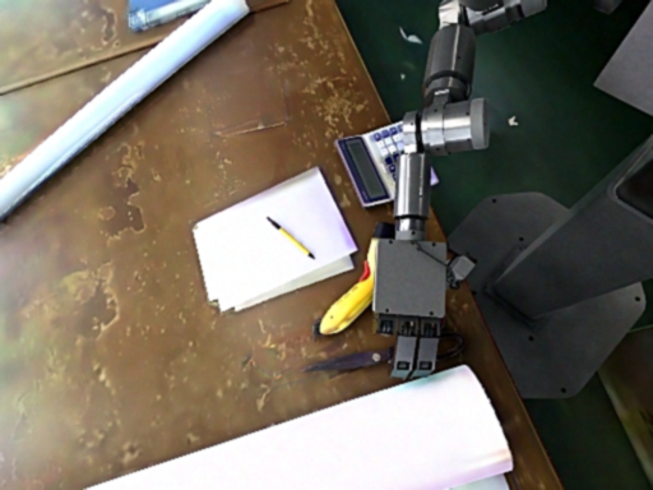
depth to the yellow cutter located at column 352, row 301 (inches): 26
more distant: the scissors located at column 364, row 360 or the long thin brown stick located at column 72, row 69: long thin brown stick
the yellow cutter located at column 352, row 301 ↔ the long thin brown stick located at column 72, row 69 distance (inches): 40
